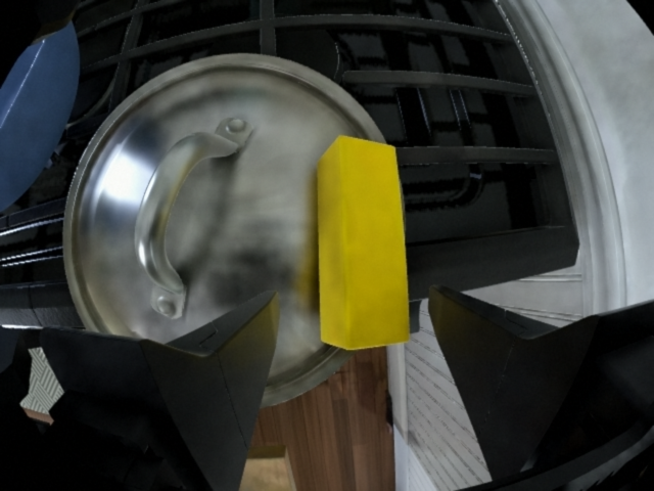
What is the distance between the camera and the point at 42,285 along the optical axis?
0.440ft

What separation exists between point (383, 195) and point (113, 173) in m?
0.145

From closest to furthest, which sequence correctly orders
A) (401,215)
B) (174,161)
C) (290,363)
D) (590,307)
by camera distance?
1. (174,161)
2. (401,215)
3. (290,363)
4. (590,307)

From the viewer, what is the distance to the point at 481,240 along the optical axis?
153 millimetres

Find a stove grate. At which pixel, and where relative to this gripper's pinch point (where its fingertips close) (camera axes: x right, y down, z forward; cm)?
(509, 251), offset (9.5, -1.8, 4.3)

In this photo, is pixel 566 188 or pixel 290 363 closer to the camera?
pixel 290 363

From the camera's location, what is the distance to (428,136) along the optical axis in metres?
0.202

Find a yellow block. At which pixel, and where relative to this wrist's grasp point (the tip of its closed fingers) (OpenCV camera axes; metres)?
[370, 316], offset (0.005, 0.004, -0.005)

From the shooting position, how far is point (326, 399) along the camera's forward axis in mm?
1041

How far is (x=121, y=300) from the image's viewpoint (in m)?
0.133

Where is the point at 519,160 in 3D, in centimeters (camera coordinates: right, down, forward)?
(12.0, -5.3, 15.9)

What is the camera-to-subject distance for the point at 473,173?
195mm

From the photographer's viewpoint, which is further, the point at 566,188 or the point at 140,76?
the point at 140,76

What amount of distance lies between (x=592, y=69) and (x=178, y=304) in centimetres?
36.5

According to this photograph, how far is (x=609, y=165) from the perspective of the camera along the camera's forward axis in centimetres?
18.1

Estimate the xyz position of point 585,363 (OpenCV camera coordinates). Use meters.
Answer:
(0.046, 0.021, 0.038)

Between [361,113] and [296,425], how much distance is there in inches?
45.80

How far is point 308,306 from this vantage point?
13.8 centimetres

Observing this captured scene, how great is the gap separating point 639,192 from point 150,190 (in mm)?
320
